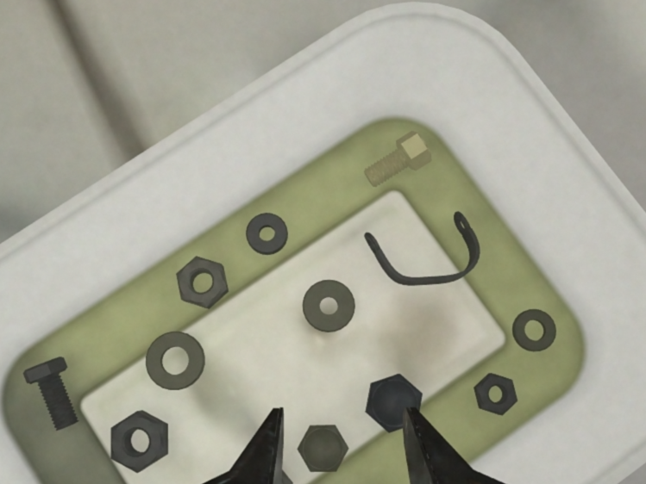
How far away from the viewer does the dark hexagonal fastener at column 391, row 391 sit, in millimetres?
186 mm
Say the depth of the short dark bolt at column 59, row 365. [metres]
0.19 m
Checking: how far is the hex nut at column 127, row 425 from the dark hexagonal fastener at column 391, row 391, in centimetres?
8 cm
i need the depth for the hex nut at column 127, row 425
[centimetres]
19 cm
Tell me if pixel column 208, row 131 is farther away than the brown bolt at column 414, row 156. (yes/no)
No
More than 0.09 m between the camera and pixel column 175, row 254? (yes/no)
Yes
